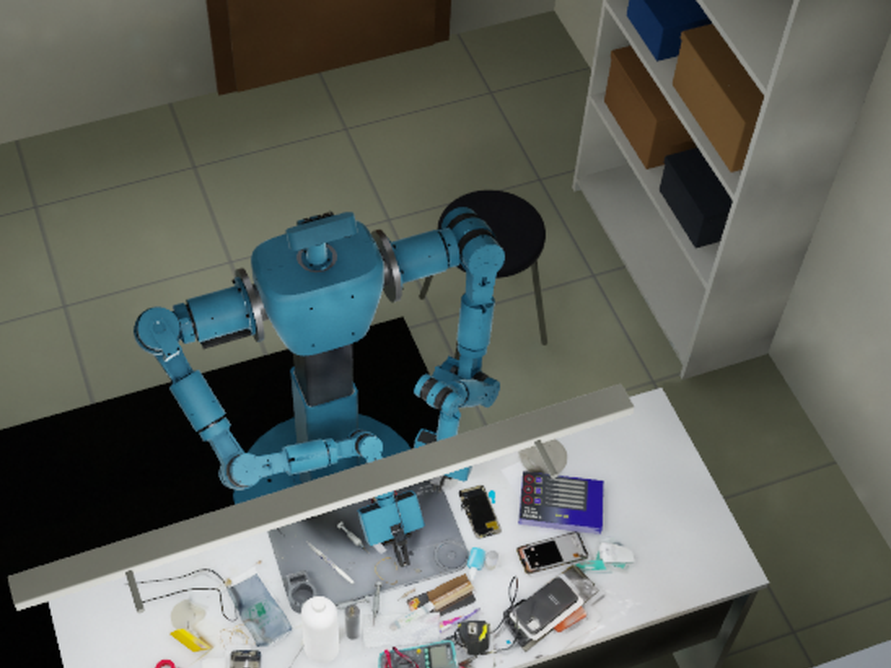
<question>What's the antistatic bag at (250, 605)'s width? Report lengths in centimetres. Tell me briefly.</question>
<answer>Close to 9 cm.</answer>
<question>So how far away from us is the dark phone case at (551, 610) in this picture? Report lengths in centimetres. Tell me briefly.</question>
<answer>The depth is 338 cm.</answer>
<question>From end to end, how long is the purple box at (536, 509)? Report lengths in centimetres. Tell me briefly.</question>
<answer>21 cm end to end.</answer>
